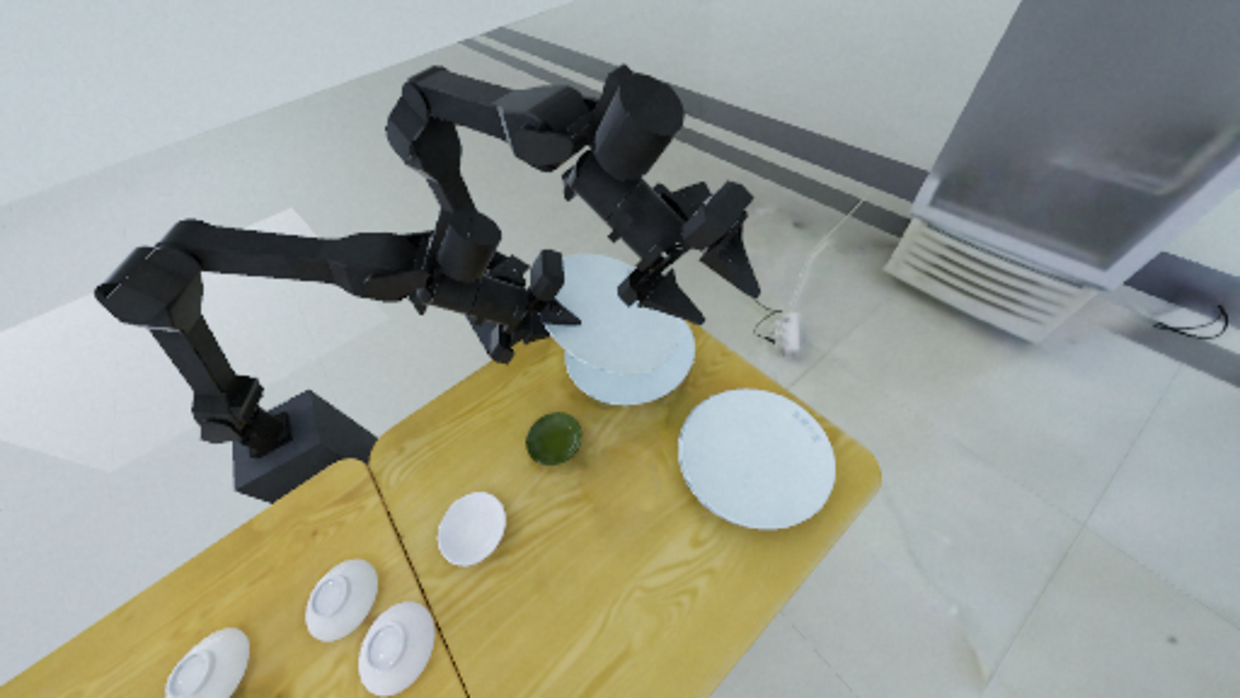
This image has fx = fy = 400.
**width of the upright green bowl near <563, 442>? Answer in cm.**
8.8 cm

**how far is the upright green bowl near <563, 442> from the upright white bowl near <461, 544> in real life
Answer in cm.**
19.7 cm

